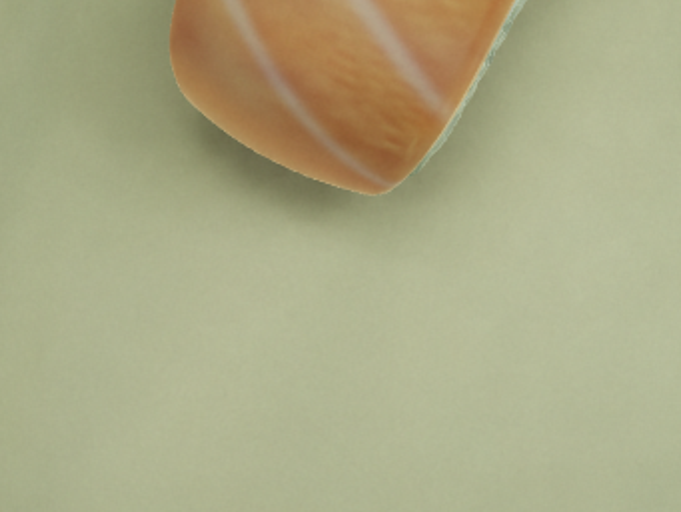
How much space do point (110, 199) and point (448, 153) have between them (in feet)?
0.129

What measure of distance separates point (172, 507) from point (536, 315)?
0.044m

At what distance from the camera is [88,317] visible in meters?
0.098

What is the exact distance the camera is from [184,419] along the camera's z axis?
0.313 ft

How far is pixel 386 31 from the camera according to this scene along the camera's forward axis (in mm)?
80

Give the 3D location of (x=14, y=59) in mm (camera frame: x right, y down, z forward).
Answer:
(-40, -24, 104)

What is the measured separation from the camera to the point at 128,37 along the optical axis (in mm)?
105

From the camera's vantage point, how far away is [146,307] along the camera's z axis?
9.8 cm

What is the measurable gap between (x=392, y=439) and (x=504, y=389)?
13mm

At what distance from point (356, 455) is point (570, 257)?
1.24 inches

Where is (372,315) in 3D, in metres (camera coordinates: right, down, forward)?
(0.003, 0.006, 0.098)

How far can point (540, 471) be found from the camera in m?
0.094

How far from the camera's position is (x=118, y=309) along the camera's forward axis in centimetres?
9.8

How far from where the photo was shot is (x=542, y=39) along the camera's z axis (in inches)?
4.09

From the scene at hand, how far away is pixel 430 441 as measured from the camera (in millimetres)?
95

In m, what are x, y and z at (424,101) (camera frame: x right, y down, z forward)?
(0.008, -0.014, 0.082)

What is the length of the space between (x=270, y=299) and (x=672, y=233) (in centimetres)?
4.4

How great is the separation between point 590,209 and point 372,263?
2.5 centimetres
